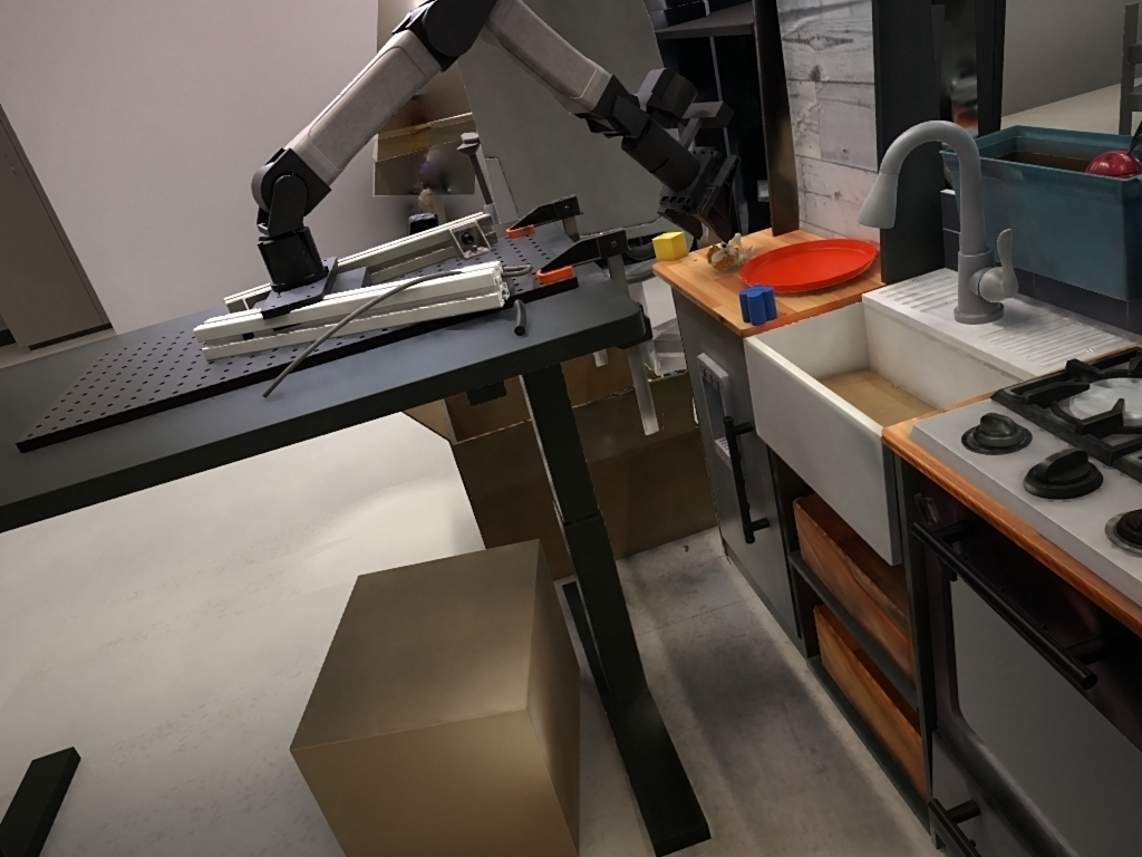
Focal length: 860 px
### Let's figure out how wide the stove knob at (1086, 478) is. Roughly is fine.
Around 3 cm across.

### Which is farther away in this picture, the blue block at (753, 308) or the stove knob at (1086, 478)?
Probably the blue block.

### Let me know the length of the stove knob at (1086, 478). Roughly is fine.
I'd put the stove knob at (1086, 478) at 5 cm.

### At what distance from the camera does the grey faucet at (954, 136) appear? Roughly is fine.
I'd say 86 cm.

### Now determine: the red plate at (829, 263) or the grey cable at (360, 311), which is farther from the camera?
The red plate is the more distant one.

